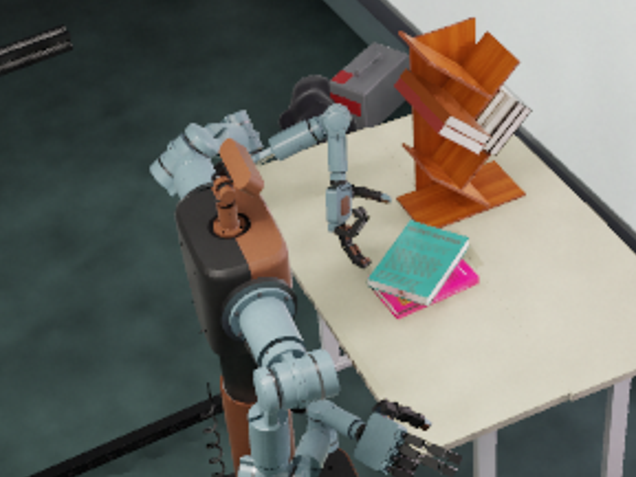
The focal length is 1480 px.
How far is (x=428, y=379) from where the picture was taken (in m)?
3.490

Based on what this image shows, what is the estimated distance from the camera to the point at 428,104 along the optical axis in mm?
3587

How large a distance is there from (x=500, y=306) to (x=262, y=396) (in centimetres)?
97.4

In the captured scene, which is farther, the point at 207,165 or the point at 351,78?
the point at 351,78

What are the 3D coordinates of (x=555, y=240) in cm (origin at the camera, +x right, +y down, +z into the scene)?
(61.0, 0.6, 381.3)

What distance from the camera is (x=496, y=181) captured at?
3.992 metres

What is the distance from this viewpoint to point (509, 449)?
14.260 ft

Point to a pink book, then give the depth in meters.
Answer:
[465,280], 3.688 meters

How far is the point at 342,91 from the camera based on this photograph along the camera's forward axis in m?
5.427

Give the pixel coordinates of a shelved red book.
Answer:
[458,139]

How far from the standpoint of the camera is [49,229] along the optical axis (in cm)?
524.4

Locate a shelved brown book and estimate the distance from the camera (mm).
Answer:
(436, 95), 3628 mm

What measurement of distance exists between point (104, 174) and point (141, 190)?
0.596 ft

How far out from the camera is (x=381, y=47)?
5.576m

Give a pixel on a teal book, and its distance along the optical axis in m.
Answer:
[432, 253], 3.725 m

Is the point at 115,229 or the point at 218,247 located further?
the point at 115,229

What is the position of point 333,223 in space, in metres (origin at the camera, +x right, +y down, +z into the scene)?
(0.038, -0.038, 3.658)

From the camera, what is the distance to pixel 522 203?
3931 mm

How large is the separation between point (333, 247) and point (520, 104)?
1.992 feet

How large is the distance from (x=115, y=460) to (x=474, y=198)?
1.392 m

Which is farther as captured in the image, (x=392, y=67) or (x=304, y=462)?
(x=392, y=67)
